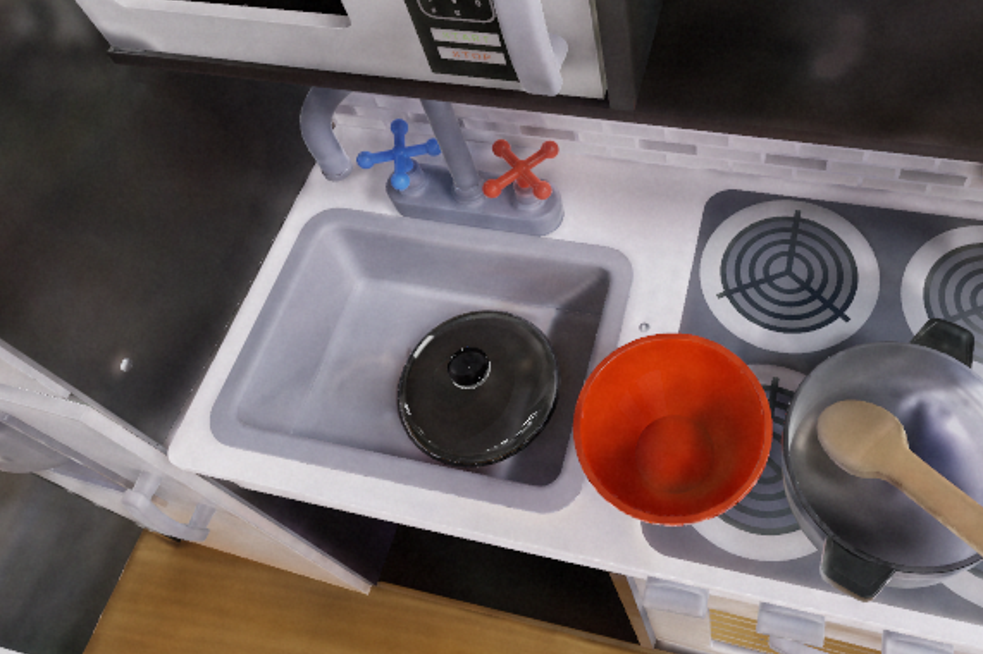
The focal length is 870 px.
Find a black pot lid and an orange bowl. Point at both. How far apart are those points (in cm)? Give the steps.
Black pot lid: at (460, 403), depth: about 60.9 cm
Orange bowl: at (655, 393), depth: about 53.0 cm
Offset in the image plane: about 13.3 cm
Depth offset = 60.9 - 53.0 = 7.9 cm
Total distance = sqrt(offset in the image plane^2 + depth offset^2) = sqrt(13.3^2 + 7.9^2) = 15.5 cm
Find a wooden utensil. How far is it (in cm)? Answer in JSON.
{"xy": [875, 432], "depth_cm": 48.8}
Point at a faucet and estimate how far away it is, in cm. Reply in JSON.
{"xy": [322, 145], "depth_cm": 51.8}
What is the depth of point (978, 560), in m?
0.419
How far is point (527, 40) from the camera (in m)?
0.346
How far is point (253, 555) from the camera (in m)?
0.900
